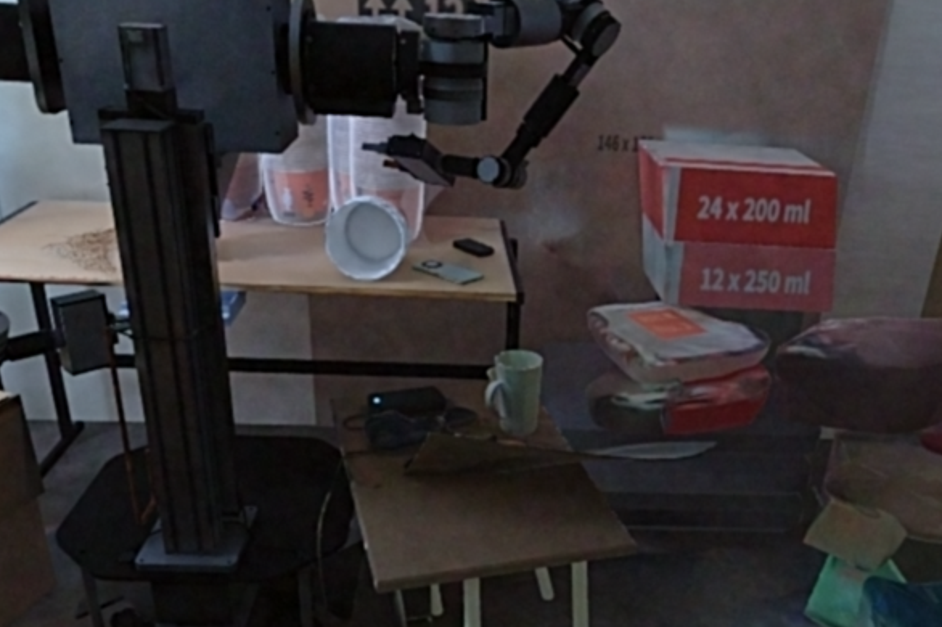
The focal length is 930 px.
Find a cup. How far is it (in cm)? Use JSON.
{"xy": [516, 365], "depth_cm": 182.2}
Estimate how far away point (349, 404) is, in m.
1.893
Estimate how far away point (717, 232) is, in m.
2.210
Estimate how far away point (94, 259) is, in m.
1.967
